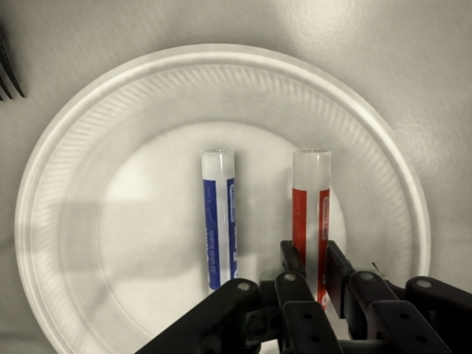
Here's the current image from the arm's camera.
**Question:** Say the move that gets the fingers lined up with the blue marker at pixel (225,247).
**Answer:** left: 43 millimetres / up: 2 millimetres

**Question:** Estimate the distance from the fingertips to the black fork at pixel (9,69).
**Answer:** about 190 millimetres

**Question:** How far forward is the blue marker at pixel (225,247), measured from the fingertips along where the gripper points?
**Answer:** about 6 millimetres

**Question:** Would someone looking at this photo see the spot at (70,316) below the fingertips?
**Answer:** yes

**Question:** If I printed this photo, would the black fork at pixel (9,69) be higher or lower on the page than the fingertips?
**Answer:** higher

